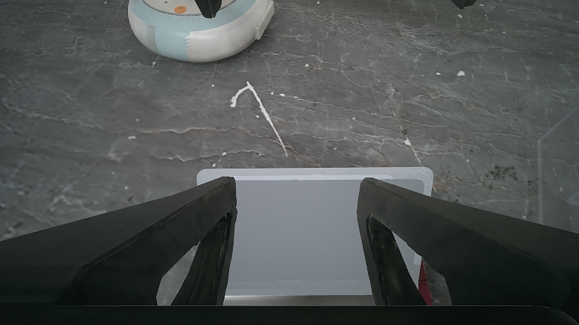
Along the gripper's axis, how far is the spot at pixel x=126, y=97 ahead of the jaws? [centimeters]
It's 13.1 centimeters.
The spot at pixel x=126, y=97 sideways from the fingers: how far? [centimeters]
It comes to 11.8 centimeters left.
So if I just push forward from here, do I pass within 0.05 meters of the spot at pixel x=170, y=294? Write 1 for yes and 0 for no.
0
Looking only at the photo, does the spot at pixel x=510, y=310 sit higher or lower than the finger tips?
The spot at pixel x=510, y=310 is lower in the photo.
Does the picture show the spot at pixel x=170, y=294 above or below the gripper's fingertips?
In the picture, the spot at pixel x=170, y=294 is below the gripper's fingertips.
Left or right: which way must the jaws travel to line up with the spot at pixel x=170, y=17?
The answer is left.
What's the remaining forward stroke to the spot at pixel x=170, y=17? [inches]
5.8 inches more.
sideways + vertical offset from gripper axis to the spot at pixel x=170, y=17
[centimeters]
Move the gripper 8.4 centimeters left and 5.0 centimeters up.
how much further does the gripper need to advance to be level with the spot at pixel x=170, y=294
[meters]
Approximately 0.020 meters.
